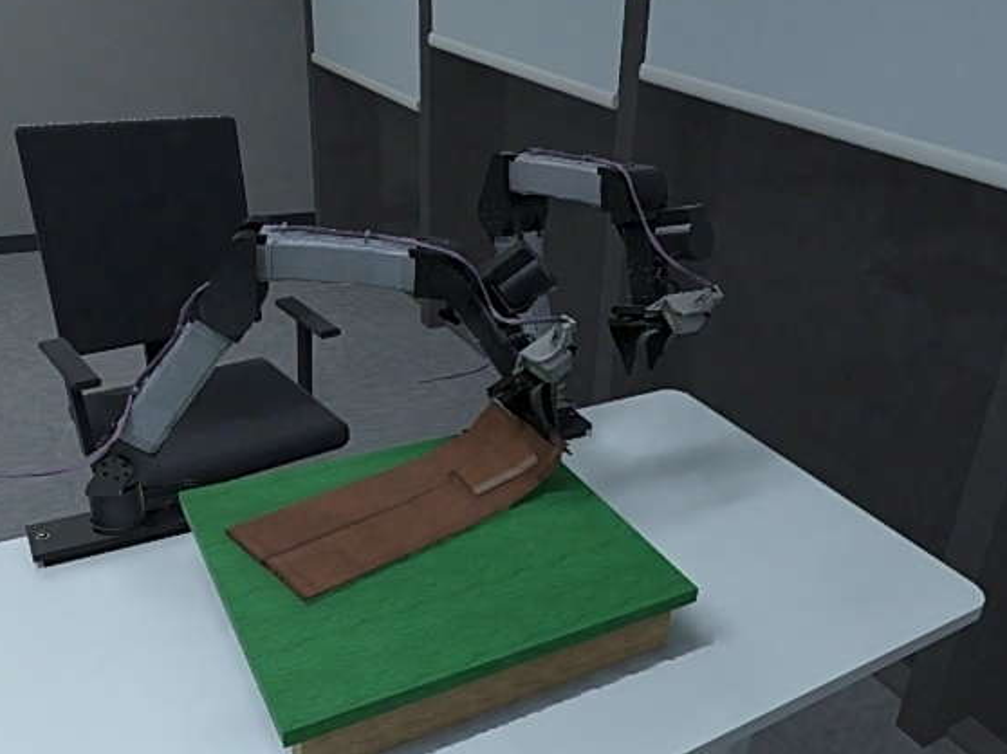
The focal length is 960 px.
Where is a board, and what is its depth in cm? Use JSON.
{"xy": [394, 635], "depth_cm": 101.1}
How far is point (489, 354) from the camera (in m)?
1.200
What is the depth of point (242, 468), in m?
1.979
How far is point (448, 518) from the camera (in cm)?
119.7
